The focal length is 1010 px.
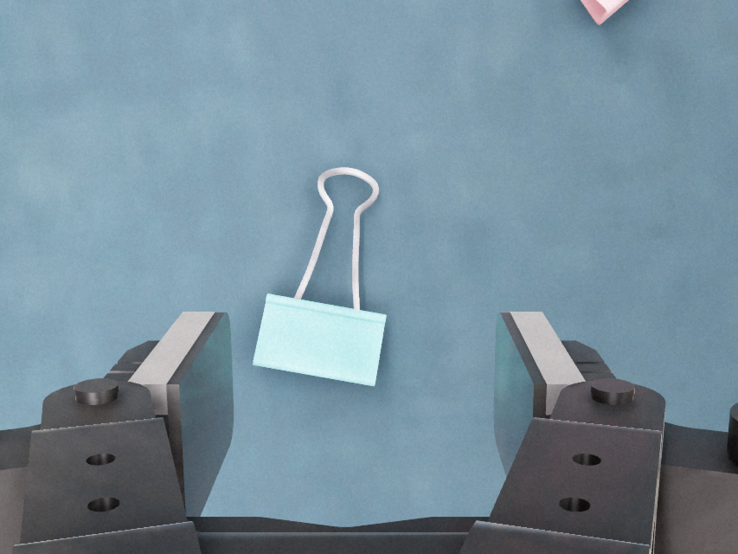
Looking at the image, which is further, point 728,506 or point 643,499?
point 728,506

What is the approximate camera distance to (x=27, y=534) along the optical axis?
0.075m

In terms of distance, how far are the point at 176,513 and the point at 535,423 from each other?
0.035 m

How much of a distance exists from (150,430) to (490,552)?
0.130ft

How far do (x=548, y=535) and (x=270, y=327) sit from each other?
7.47 inches

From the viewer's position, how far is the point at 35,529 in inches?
2.97

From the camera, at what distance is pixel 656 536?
11.2 cm

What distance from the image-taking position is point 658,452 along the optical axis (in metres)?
0.088

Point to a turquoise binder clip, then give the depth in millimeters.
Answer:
(342,341), 255 millimeters

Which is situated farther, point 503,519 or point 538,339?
point 538,339

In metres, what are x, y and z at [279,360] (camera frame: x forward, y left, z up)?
(0.252, 0.022, -0.021)

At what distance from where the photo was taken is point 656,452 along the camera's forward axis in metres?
0.088

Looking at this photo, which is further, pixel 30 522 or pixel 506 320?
pixel 506 320

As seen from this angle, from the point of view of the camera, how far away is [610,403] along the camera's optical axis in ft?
0.373

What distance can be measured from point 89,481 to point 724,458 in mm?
69

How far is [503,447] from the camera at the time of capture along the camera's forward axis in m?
0.151

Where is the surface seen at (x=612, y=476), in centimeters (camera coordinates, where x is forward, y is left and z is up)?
(8.4, -2.0, -1.7)

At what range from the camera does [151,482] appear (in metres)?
0.083
